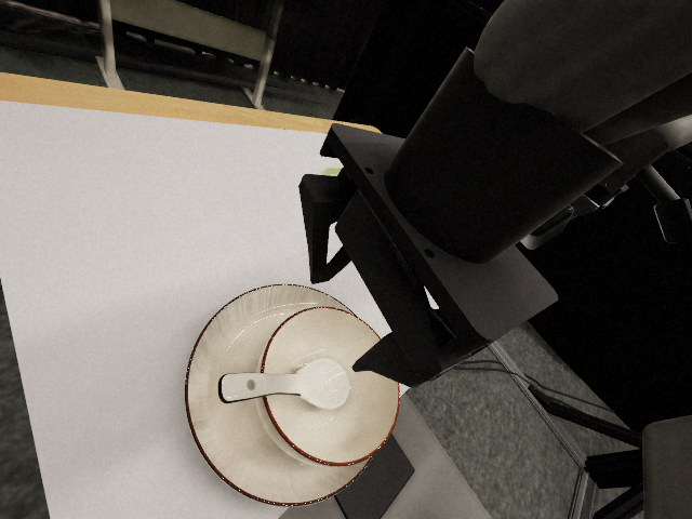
**How far are the white ceramic spoon seen at [332, 382] and the spot at [469, 394] from each other, in cm? A rough figure will do.**
~114 cm

**How far are the spot at [242, 120] and the spot at [530, 186] from each other, in cm? A rough figure will do.**
~60 cm

**How far are the spot at [573, 277] and the spot at [628, 362] from each other, in cm? A rough figure will do.**
~53 cm

**How far are the spot at [678, 493] and the spot at [483, 102] from each other, in cm? A rough figure will do.**
~40 cm

**What depth does the camera see the white ceramic spoon seen at [332, 382] at, in cm? A rough figure will do.**
~26 cm

**How far away does the spot at [242, 120] sit from the point where this was shot, in cm? A rough figure will do.**
~55 cm

**In this picture, how far from the camera is the spot at [530, 186], in cm? A rough figure will do.**
~8 cm

**How far back from the lens is the spot at [469, 394], in cm? A rough figure will do.**
~117 cm

